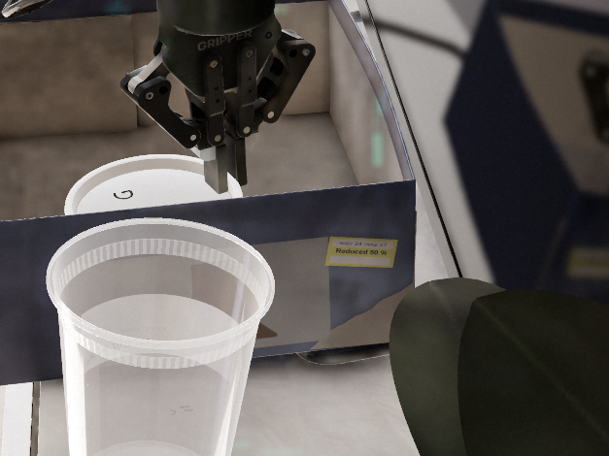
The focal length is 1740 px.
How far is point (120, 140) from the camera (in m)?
1.29
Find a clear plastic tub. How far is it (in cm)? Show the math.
Pixel: (162, 444)
Edges: (63, 371), (248, 371)
Apparent span = 248 − 63 = 185 px
Physical span ≈ 9.5 cm
Depth = focal length × physical span / apparent span = 1740 × 9.5 / 185 = 89.4 cm
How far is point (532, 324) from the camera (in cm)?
46.7
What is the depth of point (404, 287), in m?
1.06
